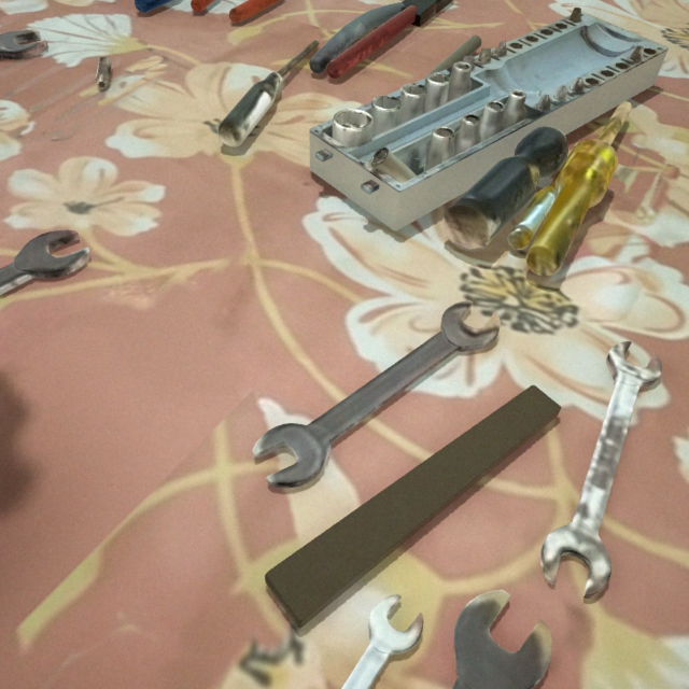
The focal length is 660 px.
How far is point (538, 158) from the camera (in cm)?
29.5
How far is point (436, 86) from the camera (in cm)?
31.3
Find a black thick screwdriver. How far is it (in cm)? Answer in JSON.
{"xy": [475, 234], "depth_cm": 26.8}
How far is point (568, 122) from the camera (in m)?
0.334
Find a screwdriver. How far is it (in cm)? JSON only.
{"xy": [244, 111], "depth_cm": 32.1}
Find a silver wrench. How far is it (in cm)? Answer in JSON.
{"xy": [587, 543], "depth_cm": 19.2}
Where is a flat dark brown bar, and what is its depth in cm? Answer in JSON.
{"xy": [413, 493], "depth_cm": 19.9}
